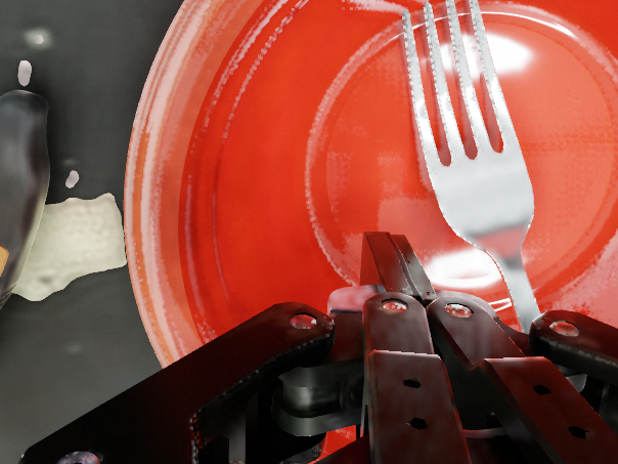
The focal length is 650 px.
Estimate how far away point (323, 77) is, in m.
0.17
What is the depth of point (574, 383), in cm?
11.6
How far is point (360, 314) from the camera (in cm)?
13.1
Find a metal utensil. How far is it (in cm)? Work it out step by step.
Position in the image: (478, 208)
Endpoints: (430, 181), (521, 154)
Size in pixels = sqrt((521 - 430)**2 + (181 - 154)**2) = 95 px
True size ~ 2.5 cm
Distance = focal length * true size / size in pixels = 650 * 2.5 / 95 = 17.1 cm
